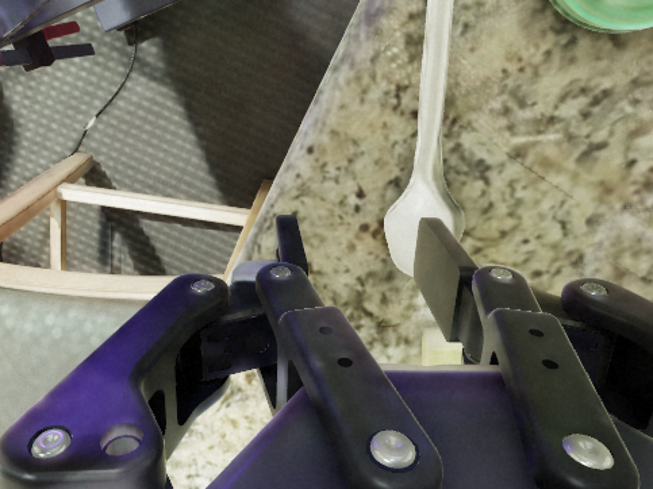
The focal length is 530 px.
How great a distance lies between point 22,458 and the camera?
72 mm

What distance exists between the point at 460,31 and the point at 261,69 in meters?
0.997

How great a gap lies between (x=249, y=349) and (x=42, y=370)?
0.709m

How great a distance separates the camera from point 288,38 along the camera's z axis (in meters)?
1.128

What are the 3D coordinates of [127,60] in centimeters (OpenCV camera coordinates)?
(-46.9, -43.4, 114.2)

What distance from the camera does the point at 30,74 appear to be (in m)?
1.153

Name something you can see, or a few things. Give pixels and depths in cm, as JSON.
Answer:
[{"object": "white spoon", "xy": [430, 184], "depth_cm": 25.2}, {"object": "wooden chair", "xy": [49, 330], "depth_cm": 69.3}]

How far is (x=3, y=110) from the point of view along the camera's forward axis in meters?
1.187

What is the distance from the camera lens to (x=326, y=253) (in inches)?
10.79

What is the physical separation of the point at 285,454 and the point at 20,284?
77.3 centimetres

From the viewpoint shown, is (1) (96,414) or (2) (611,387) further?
(2) (611,387)

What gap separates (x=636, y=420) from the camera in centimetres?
12.5

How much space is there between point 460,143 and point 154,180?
1131mm

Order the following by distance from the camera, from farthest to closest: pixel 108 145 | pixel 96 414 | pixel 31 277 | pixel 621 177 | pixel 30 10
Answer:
1. pixel 108 145
2. pixel 31 277
3. pixel 30 10
4. pixel 621 177
5. pixel 96 414

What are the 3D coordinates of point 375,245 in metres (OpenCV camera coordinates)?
(0.022, -0.001, 0.272)

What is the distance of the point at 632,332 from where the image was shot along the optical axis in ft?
0.387

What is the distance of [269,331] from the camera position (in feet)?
0.402
